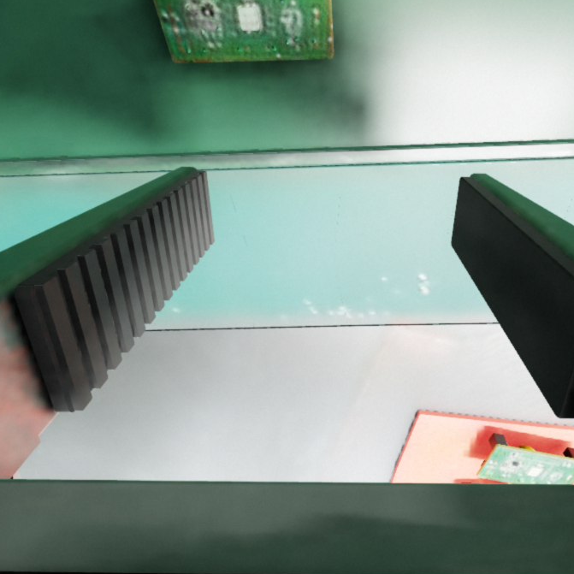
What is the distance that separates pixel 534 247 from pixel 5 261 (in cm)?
7.6

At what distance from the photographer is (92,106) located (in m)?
0.164

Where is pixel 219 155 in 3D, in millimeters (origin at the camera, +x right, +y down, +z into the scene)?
(-25, -56, 163)

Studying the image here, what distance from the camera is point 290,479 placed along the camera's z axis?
27.7 centimetres

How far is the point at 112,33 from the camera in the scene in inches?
5.80

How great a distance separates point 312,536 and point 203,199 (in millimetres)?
92

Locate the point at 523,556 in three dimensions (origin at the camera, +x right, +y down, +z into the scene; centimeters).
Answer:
(1.3, 1.4, 2.1)

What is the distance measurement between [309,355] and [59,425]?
15.9cm

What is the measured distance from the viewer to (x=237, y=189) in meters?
0.169

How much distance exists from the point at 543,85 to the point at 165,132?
0.152m

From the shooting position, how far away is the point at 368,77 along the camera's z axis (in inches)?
5.48

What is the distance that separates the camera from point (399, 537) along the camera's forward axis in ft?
0.077

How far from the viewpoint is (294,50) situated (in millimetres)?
129

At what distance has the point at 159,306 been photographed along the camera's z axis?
0.085m

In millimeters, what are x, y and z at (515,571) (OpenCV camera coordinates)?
(12, 15, 21)

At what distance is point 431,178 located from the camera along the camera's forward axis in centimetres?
15.2
